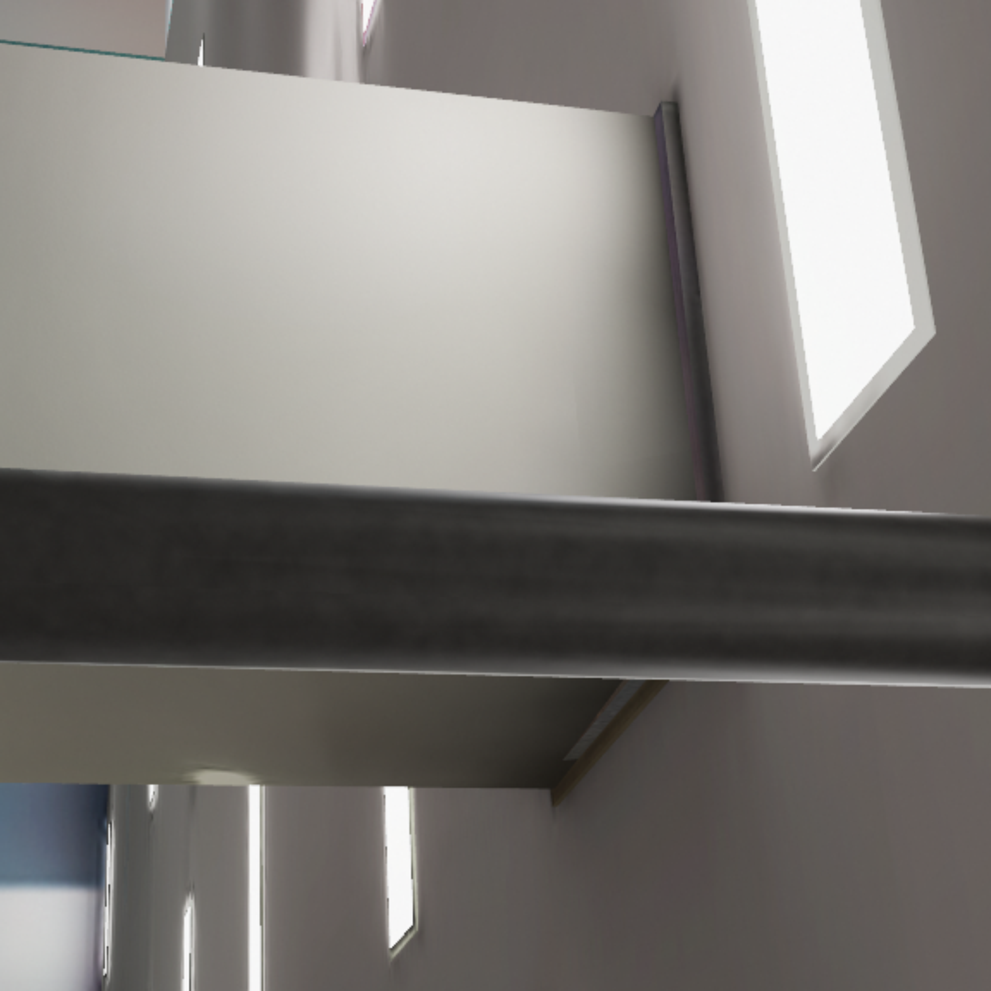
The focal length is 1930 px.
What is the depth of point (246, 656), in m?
0.18
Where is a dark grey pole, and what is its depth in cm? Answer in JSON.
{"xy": [276, 590], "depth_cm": 17.7}
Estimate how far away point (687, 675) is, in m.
0.19
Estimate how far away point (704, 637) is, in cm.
18.8
